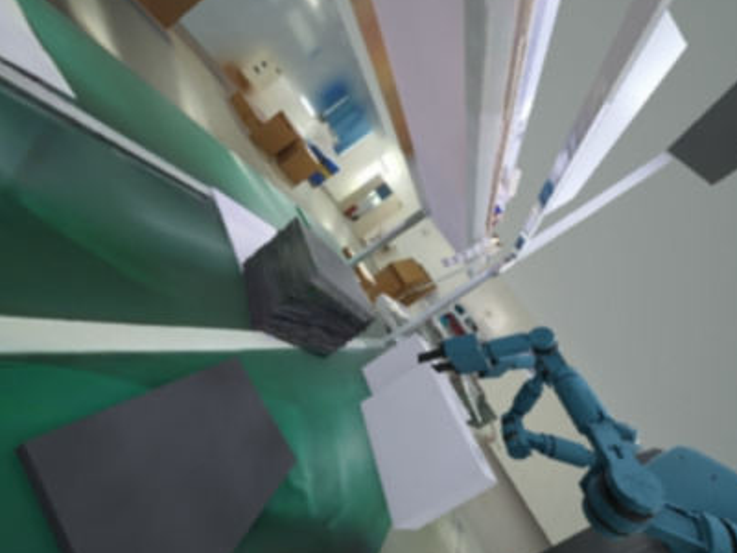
Query: Which sits further from the lens, the white box located at (439, 448) or pixel (190, 456)?
Result: The white box located at (439, 448).
Query: If I'm looking through this camera, how far away is pixel (96, 507), in millimeters?
Result: 257 millimetres.
Query: Pixel (188, 400) or pixel (452, 317): which one is farther away from the camera?
Result: Pixel (452, 317).
Query: From where the camera stands, is pixel (266, 288) or pixel (23, 467) closer?
Result: Pixel (23, 467).
Query: What is the distance between the white box located at (439, 448) and pixel (96, 507), measured point to point, in millimeters?
Result: 568 millimetres.
